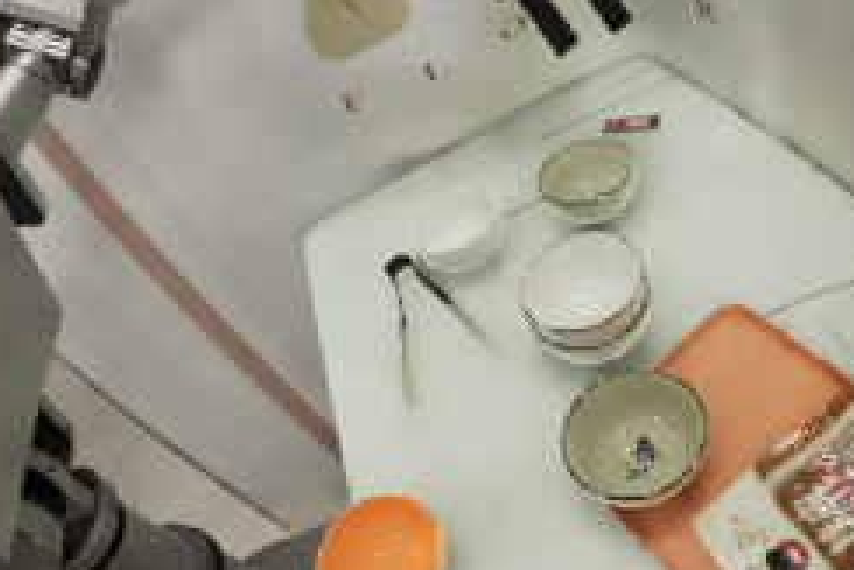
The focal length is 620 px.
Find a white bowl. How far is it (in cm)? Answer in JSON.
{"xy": [463, 232], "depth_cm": 76.8}
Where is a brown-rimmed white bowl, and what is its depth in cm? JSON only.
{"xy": [600, 291], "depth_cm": 57.3}
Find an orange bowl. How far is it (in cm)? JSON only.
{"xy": [379, 557], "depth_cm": 51.7}
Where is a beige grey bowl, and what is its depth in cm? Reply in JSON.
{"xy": [572, 180], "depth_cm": 72.5}
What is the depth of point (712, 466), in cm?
43.8
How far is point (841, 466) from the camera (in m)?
0.362
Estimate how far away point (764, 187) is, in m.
0.602
